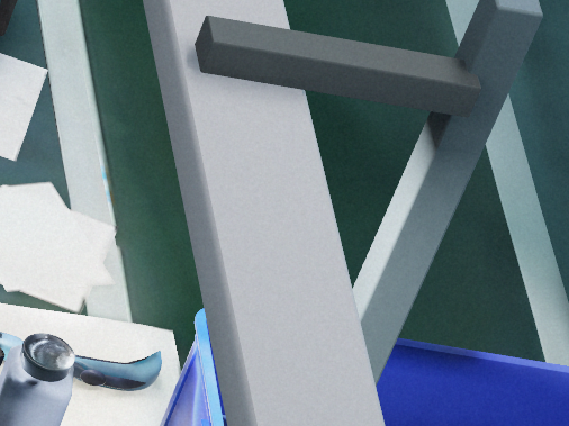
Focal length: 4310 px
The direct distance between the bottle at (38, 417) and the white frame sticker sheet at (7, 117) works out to 1.7 ft.
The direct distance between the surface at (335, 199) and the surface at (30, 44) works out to 1.2 ft.
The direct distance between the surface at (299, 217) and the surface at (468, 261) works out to 4.4 ft.
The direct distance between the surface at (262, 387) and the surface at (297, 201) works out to 0.7 ft.
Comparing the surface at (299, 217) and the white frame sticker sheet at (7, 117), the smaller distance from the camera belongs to the surface at (299, 217).
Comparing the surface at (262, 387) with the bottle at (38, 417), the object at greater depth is the bottle at (38, 417).
